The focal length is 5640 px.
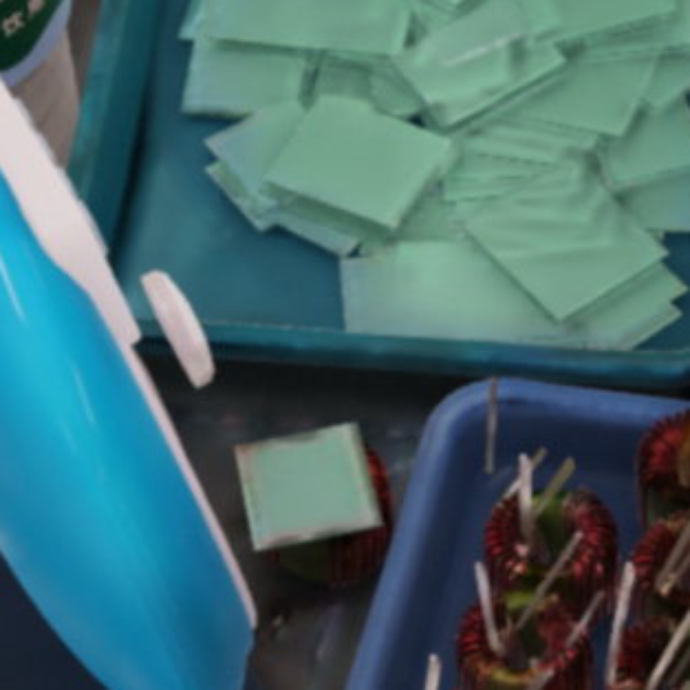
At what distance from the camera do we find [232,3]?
2.09 metres

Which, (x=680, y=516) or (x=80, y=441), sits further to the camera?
(x=680, y=516)

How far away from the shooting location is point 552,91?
2052 millimetres

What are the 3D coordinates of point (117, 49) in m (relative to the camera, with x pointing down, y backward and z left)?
(-0.108, -2.058, 0.083)

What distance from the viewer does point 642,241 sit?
200.5 cm

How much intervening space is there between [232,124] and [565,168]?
12.7cm

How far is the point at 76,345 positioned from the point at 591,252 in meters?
0.34

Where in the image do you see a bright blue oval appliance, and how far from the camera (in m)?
[38,459], 1.717 m

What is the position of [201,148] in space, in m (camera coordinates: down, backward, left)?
(-0.072, -2.061, 0.052)

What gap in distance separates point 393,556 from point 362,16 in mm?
258

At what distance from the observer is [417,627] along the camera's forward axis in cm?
190.9

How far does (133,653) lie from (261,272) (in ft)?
0.97

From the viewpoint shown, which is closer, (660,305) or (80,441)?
(80,441)

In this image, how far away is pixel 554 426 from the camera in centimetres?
195.1

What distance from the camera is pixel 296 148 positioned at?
2.04 m

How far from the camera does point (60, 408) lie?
1.71 m

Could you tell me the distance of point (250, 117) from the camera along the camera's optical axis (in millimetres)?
2057

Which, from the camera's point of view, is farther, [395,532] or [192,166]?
[192,166]
